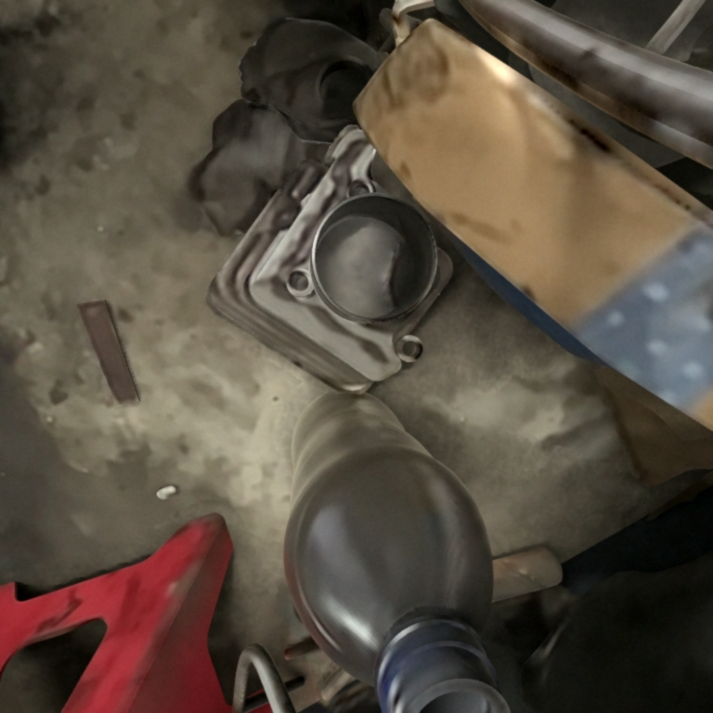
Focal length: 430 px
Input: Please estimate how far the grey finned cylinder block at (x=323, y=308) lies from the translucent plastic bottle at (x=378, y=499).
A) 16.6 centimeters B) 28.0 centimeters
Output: A
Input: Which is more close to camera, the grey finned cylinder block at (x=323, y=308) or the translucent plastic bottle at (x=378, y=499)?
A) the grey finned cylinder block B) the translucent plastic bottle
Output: B
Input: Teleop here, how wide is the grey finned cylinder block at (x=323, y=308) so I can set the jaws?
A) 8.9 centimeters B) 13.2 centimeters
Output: B
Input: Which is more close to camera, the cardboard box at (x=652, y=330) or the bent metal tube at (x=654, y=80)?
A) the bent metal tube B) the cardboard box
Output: A
